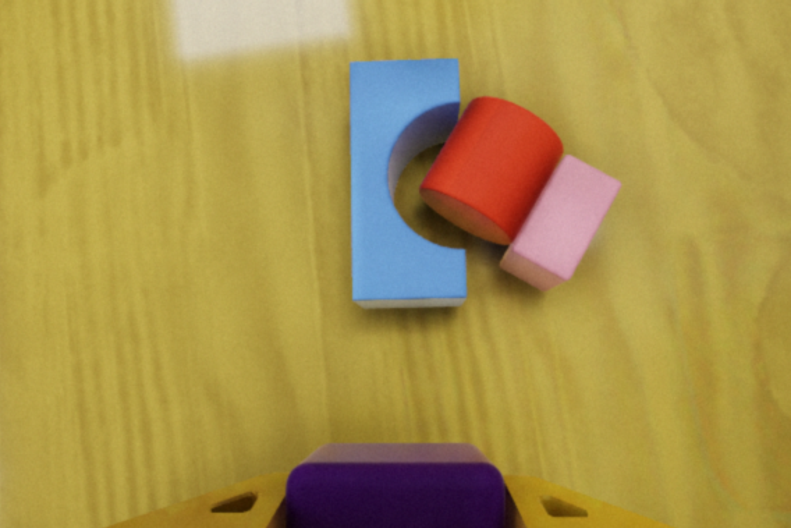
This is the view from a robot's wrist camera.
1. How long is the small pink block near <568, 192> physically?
36 mm
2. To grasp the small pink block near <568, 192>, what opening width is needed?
16 mm
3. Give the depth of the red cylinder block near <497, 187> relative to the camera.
146 mm
